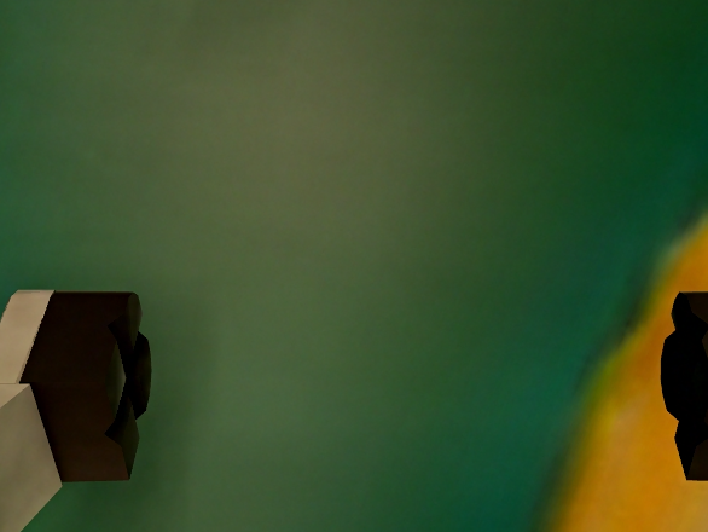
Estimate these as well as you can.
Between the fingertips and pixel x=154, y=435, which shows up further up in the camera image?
The fingertips

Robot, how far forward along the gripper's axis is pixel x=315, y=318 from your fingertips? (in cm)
About 3.4 centimetres

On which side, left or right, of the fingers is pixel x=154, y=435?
Left

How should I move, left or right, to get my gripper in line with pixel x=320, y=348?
Left

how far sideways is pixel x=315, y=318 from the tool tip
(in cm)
1.5 centimetres to the left

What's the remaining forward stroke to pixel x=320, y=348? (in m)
About 0.032 metres

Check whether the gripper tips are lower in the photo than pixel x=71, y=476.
No

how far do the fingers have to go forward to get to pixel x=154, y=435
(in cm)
About 2.5 centimetres

